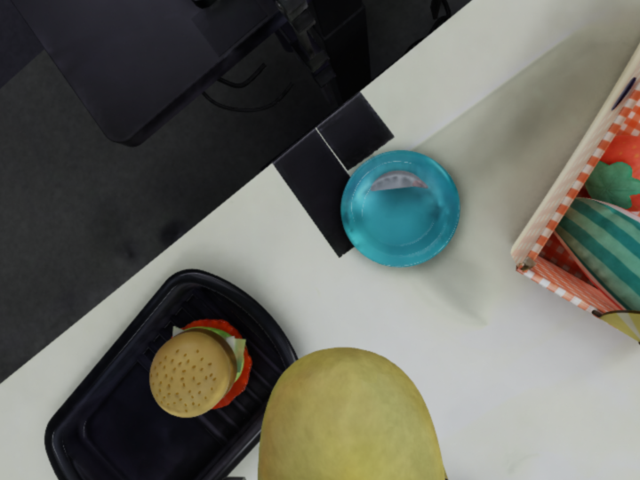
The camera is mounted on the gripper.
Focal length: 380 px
depth from camera for the toy burger at (222, 357)
Tell me briefly. Answer: Its depth is about 12.0 inches.
I need the actual distance from the toy burger at (222, 357) to the teal plate at (419, 211), not the on-screen one. Tell me briefly. Answer: Approximately 7.9 inches.
Need depth of the teal plate at (419, 211) from the camera. Tell me briefly. Answer: About 12.8 inches.
Please compare the surface at (15, 429) and the surface at (435, 170) and say which is nearer to the camera. Tell me briefly. Answer: The surface at (435, 170) is nearer.
The surface at (540, 33) — depth? Tell me briefly. Answer: I'd say 12.1 inches.
From this vantage point, how far off is the surface at (489, 140)? Tell me briefly. Answer: The surface at (489, 140) sits about 12.5 inches away.
Please compute the straight-line distance between the surface at (15, 429) and the surface at (287, 174). Tell me briefly. Answer: I get 15.2 inches.
